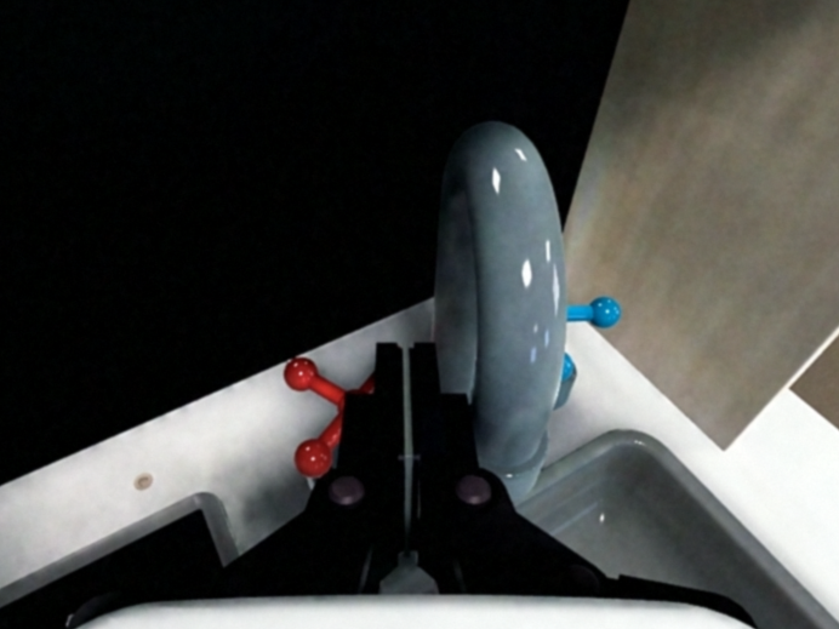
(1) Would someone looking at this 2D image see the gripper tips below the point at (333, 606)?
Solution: no
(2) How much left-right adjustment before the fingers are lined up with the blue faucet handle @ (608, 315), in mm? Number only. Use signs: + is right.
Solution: 81
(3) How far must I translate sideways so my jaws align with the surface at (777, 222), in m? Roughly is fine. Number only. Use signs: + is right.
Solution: 0.13
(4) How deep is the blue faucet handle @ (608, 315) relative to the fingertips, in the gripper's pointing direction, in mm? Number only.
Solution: 78
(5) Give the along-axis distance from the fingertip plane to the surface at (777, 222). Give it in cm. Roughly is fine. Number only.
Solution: 7
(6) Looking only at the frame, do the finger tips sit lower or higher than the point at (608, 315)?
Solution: lower
